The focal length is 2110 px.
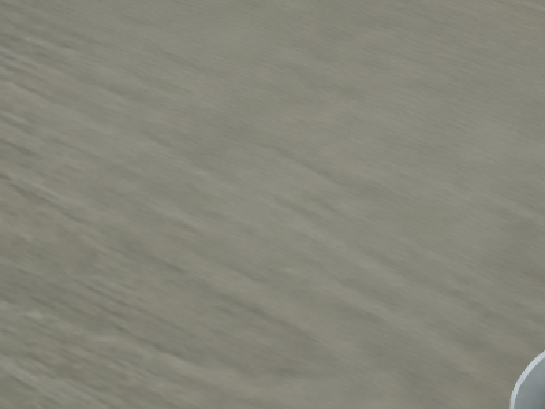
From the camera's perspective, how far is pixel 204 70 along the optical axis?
20.73 inches

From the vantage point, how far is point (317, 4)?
1.774 feet

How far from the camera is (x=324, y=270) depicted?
1.540 feet

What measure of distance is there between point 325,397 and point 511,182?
0.248 ft

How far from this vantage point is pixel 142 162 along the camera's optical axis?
504mm

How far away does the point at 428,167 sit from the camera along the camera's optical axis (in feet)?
1.608

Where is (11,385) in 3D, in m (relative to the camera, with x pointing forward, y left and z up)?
(0.455, 0.056, -0.039)

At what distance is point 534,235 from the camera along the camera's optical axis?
46.9cm

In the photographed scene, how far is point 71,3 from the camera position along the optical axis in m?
0.554

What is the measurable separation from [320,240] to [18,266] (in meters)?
0.069

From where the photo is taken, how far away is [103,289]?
1.554 feet

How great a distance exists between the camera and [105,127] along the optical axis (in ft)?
1.689

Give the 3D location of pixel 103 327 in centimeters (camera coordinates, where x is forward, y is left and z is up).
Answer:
(46.5, 3.7, -2.7)

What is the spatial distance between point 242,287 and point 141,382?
1.33 inches

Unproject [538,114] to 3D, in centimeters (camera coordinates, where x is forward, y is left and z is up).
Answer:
(49.9, -6.3, 2.1)
